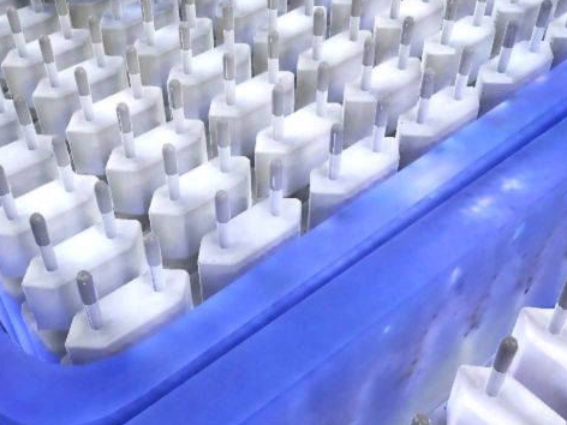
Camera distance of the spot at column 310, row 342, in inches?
About 7 in
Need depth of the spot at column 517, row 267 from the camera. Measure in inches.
About 9 in
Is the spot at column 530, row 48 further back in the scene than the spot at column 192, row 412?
Yes
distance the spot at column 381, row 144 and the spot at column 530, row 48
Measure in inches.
About 3 in
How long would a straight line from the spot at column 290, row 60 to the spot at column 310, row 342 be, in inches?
About 5 in
